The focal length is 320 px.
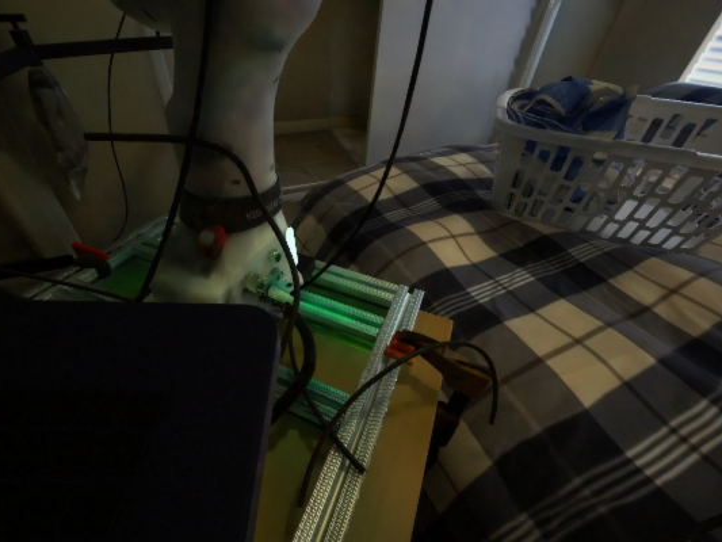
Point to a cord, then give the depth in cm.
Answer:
(309,361), 32.1 cm

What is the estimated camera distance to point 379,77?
148.6 centimetres

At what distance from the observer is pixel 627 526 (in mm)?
385

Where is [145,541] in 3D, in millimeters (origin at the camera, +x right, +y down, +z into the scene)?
(-76, 94, 105)

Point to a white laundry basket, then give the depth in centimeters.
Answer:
(645, 213), 97.5 centimeters

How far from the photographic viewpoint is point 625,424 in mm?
461

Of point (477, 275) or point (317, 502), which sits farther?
point (477, 275)

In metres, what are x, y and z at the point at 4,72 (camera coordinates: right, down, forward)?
(-0.673, -0.374, 0.545)

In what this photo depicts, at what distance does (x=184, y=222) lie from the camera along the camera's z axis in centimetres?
35.3

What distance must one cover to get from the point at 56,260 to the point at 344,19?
2026 mm

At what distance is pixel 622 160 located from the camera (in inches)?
27.60

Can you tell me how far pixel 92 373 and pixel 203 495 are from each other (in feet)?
0.29

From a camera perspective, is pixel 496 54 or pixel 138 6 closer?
pixel 138 6

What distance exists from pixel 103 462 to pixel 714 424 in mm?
667

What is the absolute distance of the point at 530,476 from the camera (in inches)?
16.93

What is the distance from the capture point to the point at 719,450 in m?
0.44

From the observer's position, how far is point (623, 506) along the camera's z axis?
397 millimetres

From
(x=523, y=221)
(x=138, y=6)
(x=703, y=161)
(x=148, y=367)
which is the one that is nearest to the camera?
(x=148, y=367)

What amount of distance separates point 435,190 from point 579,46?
1.72m
